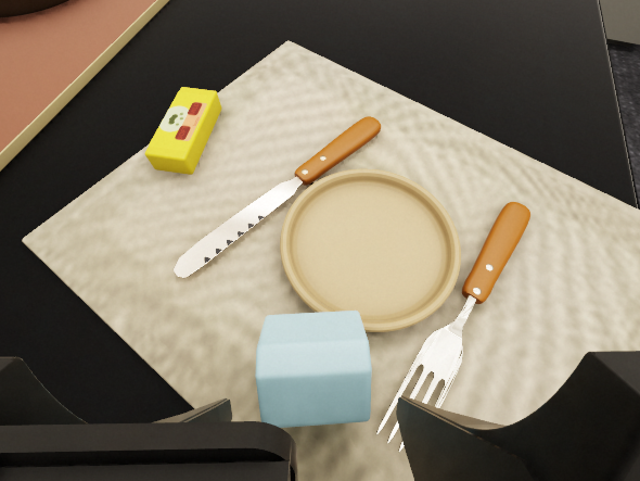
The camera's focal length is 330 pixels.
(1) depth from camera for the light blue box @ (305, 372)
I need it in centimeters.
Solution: That's 13.0 cm.
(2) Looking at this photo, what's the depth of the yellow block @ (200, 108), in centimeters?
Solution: It's about 27.6 cm away.
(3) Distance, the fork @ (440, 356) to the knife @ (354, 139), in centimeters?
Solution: Close to 17.8 cm.
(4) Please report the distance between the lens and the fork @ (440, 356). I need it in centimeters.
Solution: About 20.1 cm from the camera.
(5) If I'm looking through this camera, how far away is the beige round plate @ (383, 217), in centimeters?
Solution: Somewhere near 24.4 cm.
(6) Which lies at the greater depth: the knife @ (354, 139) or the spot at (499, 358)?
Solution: The knife @ (354, 139) is the more distant one.
